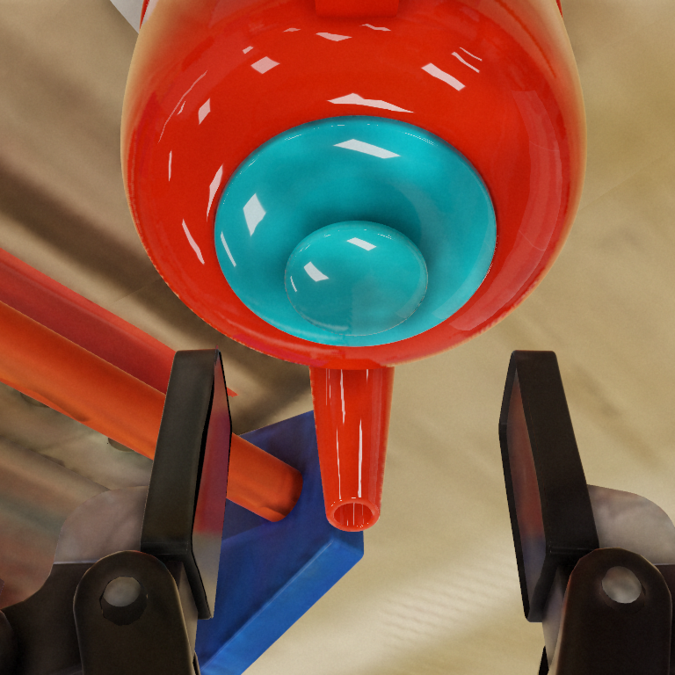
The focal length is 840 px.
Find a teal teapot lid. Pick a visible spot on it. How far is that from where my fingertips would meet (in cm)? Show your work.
Where the fingertips would meet: at (365, 371), depth ≈ 14.4 cm
Teal teapot lid: at (359, 205), depth ≈ 15.8 cm
Forward = object depth − fingertip depth = 15.8 − 14.4 = 1.4 cm
Right of the fingertips ≈ -0.1 cm
Down from the fingertips ≈ -3.1 cm
Straight-line distance = √(forward² + right² + down²) = √(1.4² + (-0.1)² + (-3.1)²) = 3.4 cm
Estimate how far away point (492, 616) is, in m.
0.479
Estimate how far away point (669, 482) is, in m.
0.391
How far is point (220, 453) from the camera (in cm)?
13.5
